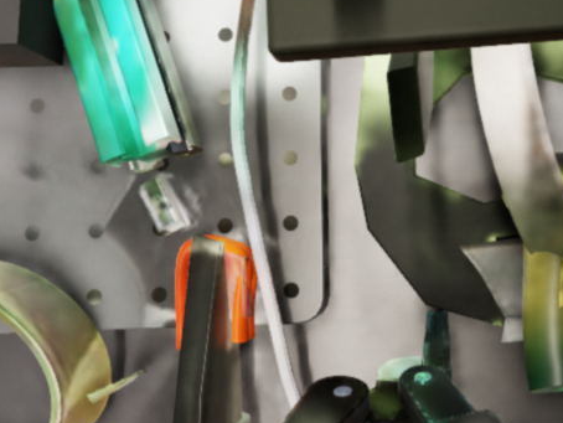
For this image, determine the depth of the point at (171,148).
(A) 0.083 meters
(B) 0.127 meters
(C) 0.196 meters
C

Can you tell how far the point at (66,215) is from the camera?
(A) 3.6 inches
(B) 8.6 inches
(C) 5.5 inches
B

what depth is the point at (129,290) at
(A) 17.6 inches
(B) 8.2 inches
B

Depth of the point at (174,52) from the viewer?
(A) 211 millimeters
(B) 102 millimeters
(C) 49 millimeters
A

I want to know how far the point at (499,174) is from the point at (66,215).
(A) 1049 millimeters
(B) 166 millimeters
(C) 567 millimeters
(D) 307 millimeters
B

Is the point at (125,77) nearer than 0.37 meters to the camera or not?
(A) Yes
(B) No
A

